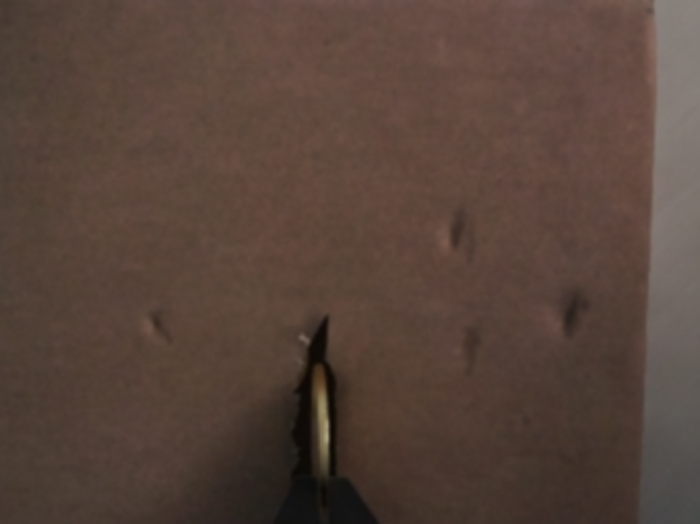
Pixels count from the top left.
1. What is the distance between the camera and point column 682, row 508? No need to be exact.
roughly 11 inches
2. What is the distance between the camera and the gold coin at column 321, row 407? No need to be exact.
roughly 5 inches
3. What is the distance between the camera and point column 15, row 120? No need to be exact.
roughly 6 inches
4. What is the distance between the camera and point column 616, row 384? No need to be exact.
roughly 6 inches
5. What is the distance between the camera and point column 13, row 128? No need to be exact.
roughly 6 inches
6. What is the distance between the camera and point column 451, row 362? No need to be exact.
roughly 6 inches
